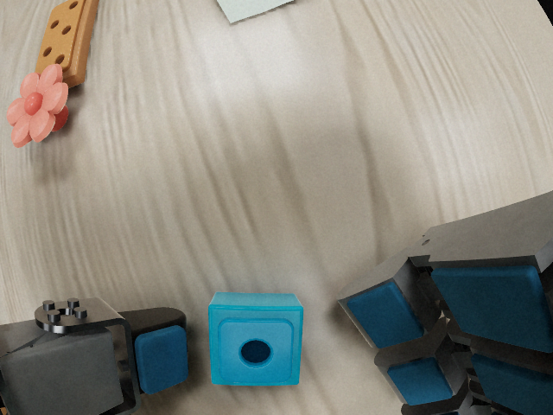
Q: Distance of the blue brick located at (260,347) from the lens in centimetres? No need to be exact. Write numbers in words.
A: Eight centimetres.
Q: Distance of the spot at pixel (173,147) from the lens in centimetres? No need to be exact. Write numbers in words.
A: Ten centimetres.
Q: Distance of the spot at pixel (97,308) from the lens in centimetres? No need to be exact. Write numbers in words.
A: Six centimetres.
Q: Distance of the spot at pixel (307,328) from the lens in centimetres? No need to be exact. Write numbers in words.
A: Ten centimetres.
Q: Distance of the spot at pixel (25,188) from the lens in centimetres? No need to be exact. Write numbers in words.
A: Ten centimetres.
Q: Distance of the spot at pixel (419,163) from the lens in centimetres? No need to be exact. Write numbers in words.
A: Eleven centimetres.
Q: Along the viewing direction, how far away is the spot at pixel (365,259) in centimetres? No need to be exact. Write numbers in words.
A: Eleven centimetres.
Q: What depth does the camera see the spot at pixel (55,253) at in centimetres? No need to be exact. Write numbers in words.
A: Ten centimetres.
